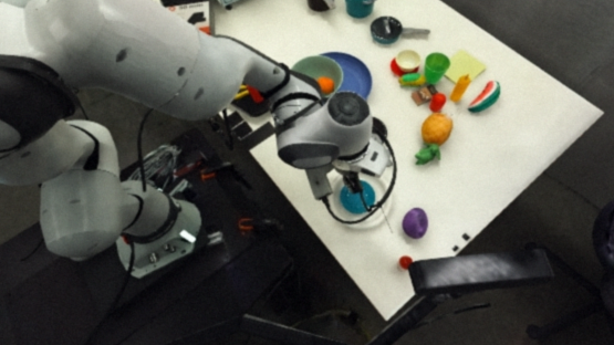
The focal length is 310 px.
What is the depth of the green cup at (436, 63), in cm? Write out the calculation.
True size ~ 9.6 cm
Edges: (436, 52), (436, 82)
Size in the image = 82 - 52 = 30 px
Distance = focal length * true size / size in the image = 310 * 9.6 / 30 = 99.2 cm
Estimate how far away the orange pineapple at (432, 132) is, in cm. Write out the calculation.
True size ~ 7.8 cm
Edges: (421, 127), (446, 139)
Size in the image = sqrt((446 - 421)**2 + (139 - 127)**2) = 28 px
Distance = focal length * true size / size in the image = 310 * 7.8 / 28 = 86.4 cm
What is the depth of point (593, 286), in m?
1.33
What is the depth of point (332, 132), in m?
0.51
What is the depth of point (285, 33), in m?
1.15
